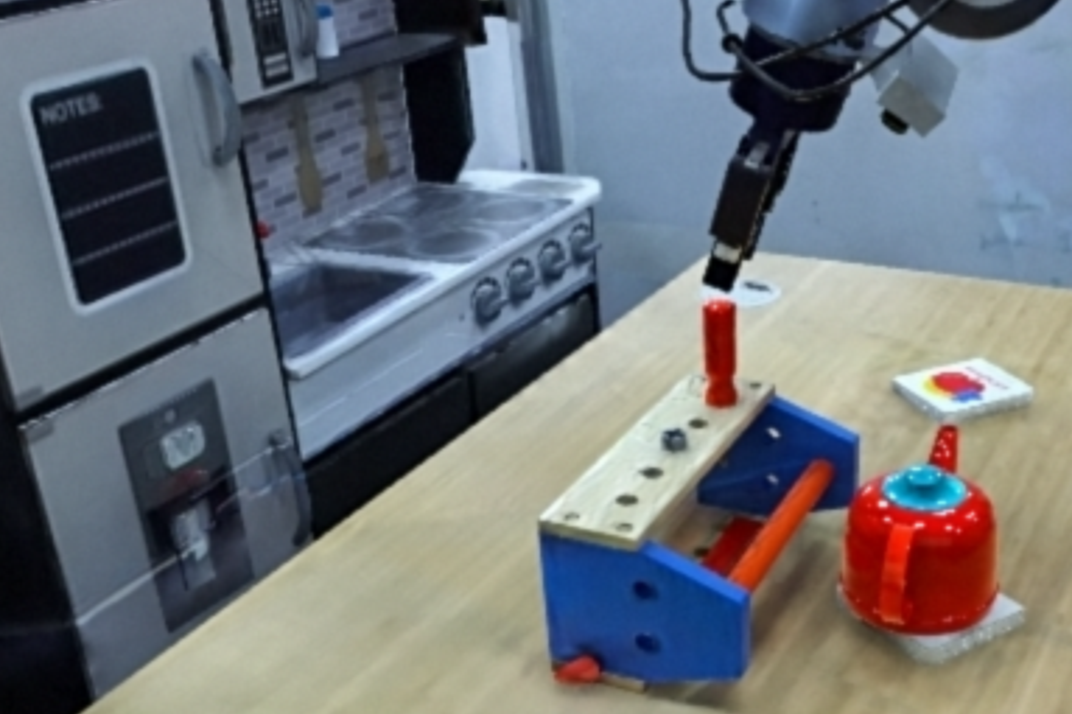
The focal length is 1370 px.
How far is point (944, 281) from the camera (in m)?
1.57
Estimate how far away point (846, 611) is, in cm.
98.3
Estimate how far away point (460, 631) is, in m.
0.98
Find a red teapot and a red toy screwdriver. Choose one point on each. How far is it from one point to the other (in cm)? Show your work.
Red teapot: pixel (919, 555), depth: about 90.2 cm
Red toy screwdriver: pixel (712, 315), depth: about 98.6 cm
Offset in the image plane: about 21.1 cm
Depth offset = 98.6 - 90.2 = 8.4 cm
Distance = sqrt(offset in the image plane^2 + depth offset^2) = sqrt(21.1^2 + 8.4^2) = 22.7 cm
